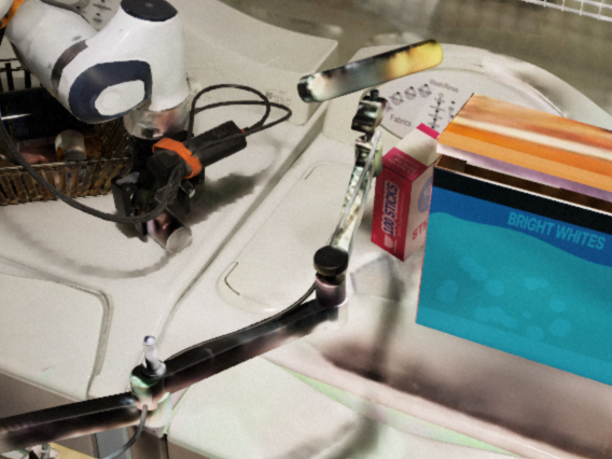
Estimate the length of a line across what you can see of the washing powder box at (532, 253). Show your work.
Physical size ≈ 31.4 cm
Edge pixels: (505, 352), (570, 119)
Size in pixels = √((570 − 505)² + (352 − 119)²) = 242 px
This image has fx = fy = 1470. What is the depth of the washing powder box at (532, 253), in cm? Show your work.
Distance = focal length × physical size / size in pixels = 1470 × 31.4 / 242 = 190.7 cm
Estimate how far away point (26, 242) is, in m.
2.040
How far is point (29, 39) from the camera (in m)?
1.816
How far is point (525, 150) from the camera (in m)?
1.738
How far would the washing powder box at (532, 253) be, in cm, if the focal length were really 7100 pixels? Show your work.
Distance = focal length × physical size / size in pixels = 7100 × 31.4 / 242 = 921.2 cm
